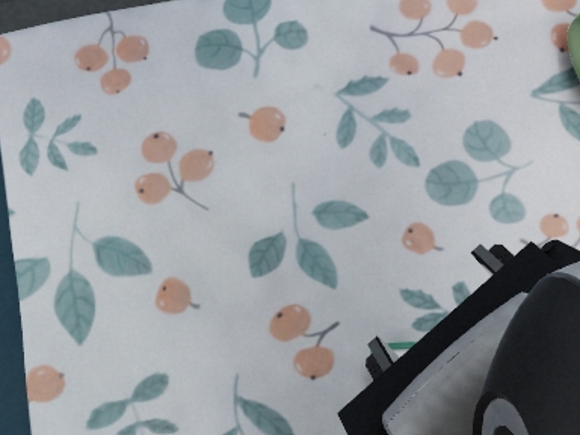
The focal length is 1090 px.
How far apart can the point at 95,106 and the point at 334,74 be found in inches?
6.51

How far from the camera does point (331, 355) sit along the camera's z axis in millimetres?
697

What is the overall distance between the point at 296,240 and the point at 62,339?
165mm

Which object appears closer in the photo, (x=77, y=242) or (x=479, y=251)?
(x=479, y=251)

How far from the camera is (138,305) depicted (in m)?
0.713

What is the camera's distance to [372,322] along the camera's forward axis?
70.0 cm

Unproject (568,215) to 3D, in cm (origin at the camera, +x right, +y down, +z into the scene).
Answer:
(18.3, -0.1, 70.8)

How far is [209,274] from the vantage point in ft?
2.345

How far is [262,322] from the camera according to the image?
0.705 meters

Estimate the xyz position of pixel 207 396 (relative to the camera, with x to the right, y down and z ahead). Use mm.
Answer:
(-52, 114, 695)

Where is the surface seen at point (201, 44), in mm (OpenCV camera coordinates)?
(-61, -120, 758)

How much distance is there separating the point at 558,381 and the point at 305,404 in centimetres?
46.9

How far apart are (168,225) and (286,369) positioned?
0.124 m

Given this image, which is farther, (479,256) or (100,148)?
(100,148)

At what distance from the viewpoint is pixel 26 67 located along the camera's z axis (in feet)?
2.502

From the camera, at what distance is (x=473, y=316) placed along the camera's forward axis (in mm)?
363

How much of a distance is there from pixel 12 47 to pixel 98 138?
9.3 cm

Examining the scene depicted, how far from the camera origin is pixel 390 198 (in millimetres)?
719

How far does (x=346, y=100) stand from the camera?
2.427 ft

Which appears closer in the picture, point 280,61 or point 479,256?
point 479,256

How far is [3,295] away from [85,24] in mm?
197
